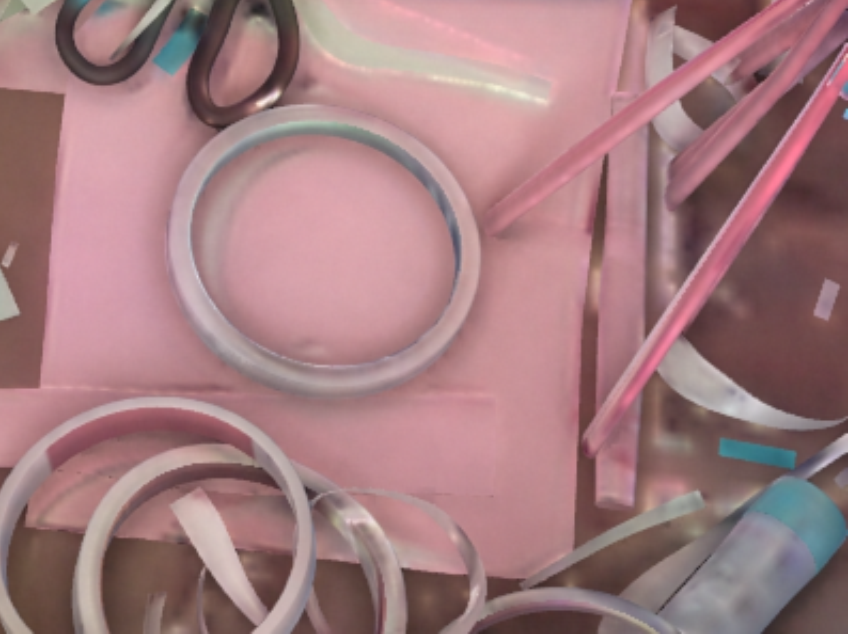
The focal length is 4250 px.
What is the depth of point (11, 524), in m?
1.14
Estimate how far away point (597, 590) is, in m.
1.17
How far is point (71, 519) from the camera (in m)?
1.15
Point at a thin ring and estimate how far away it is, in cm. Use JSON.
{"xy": [624, 611], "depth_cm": 113.6}
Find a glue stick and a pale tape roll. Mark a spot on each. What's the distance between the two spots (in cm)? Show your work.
Glue stick: pixel (727, 603), depth: about 114.4 cm
Pale tape roll: pixel (184, 274), depth: about 117.7 cm
Offset in the image plane: about 17.1 cm
Depth offset = 117.7 - 114.4 = 3.3 cm
Straight-line distance = sqrt(offset in the image plane^2 + depth offset^2) = sqrt(17.1^2 + 3.3^2) = 17.4 cm
